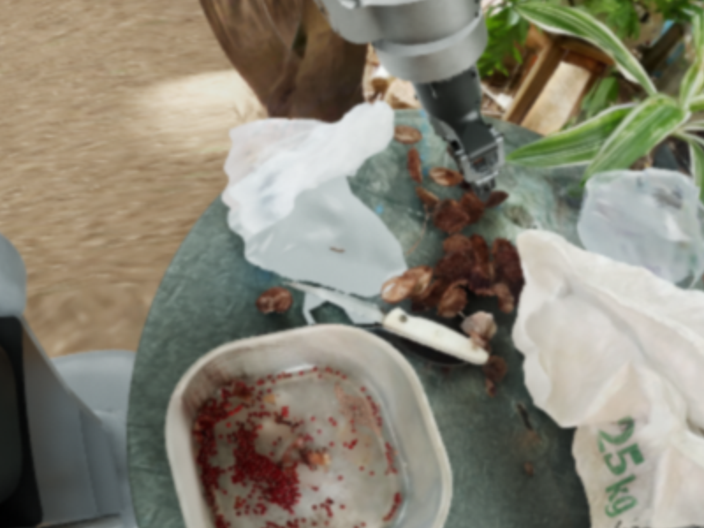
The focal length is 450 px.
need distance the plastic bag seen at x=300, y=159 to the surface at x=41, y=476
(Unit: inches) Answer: Around 15.0 inches.
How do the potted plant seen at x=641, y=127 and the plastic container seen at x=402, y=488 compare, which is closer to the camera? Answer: That would be the plastic container.
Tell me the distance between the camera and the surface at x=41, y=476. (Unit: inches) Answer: The camera is 9.6 inches from the surface at x=41, y=476.
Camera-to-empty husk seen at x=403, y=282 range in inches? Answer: About 19.3 inches.
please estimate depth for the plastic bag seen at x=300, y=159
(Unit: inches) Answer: It's roughly 18.4 inches from the lens.
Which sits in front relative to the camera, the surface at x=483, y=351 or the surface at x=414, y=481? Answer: The surface at x=414, y=481 is nearer the lens.
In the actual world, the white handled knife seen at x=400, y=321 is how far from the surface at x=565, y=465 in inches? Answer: roughly 10.2 inches
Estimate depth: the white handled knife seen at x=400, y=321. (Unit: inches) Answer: That's 18.2 inches.
